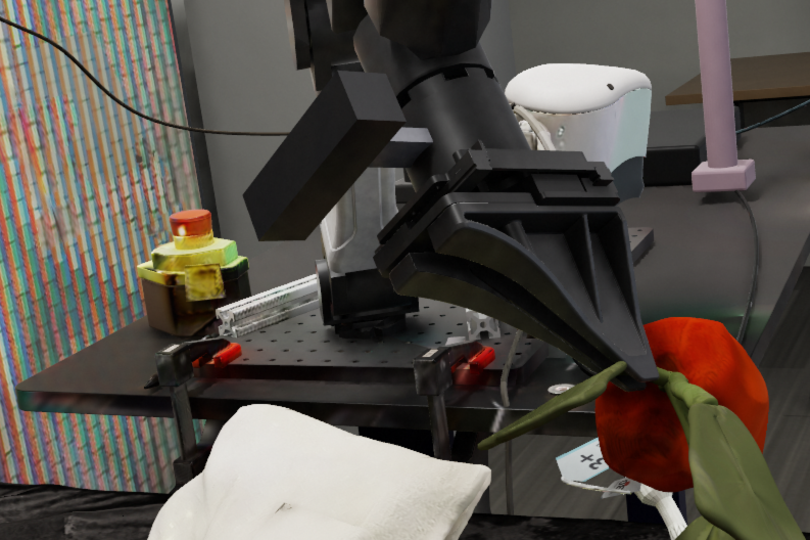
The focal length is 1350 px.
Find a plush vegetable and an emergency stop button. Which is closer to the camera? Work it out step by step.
Plush vegetable: pixel (664, 435), depth ≈ 60.7 cm
Emergency stop button: pixel (184, 266), depth ≈ 123.3 cm
Compare the depths: 60.7 < 123.3
Closer to the camera: plush vegetable
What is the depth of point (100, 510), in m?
1.041
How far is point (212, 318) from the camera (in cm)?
124.5
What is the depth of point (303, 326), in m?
1.199
